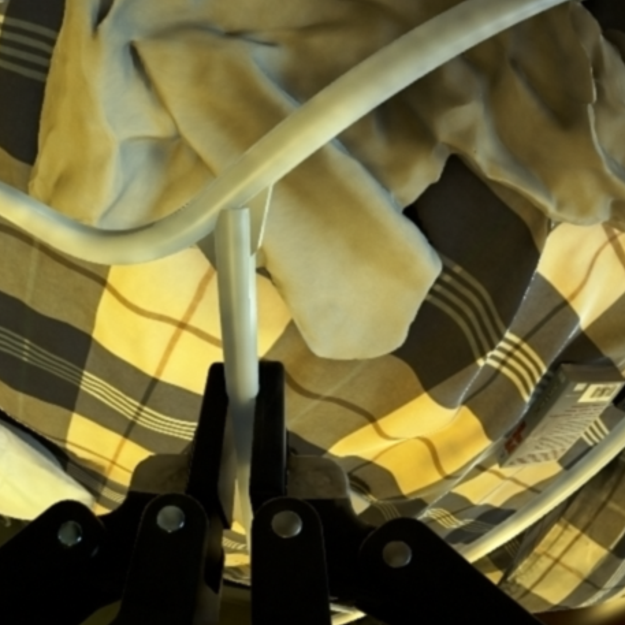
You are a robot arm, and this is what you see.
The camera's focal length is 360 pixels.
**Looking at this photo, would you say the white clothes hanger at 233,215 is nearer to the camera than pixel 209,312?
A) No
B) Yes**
B

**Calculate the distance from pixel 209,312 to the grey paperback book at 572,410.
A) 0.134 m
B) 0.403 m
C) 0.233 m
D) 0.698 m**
B

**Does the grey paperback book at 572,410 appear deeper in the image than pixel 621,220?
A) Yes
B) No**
A

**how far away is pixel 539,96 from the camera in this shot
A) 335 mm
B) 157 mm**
B

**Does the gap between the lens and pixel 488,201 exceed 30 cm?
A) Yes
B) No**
B

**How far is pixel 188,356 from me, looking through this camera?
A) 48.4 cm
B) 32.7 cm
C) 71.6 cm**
B

